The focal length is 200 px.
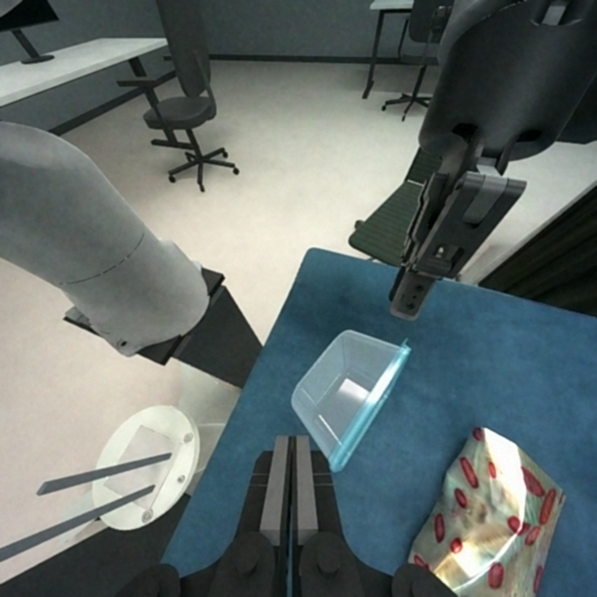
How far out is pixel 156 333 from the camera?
0.957 ft

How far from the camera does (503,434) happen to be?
0.241 metres

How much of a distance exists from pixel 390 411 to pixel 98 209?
375 mm

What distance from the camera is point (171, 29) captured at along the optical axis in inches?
43.10

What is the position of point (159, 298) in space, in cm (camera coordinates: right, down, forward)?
(-17.9, 0.1, 26.4)

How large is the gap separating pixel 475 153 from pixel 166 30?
6.043 feet

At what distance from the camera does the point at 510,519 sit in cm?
16.9

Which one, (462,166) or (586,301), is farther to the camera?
(586,301)

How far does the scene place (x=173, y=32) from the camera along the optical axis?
1.116m

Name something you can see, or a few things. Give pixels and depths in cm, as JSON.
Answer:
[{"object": "clear plastic container", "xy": [354, 354], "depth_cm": 17.3}]

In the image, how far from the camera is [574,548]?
0.635 ft

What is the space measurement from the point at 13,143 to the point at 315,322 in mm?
319

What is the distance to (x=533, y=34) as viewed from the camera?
0.308 feet

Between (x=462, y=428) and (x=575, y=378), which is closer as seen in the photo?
(x=462, y=428)

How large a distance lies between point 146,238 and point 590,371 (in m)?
0.587

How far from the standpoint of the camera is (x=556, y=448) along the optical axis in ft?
0.761

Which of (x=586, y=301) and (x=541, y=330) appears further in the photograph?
(x=586, y=301)

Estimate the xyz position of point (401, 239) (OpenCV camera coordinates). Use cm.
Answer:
(39.3, -22.6, 77.8)
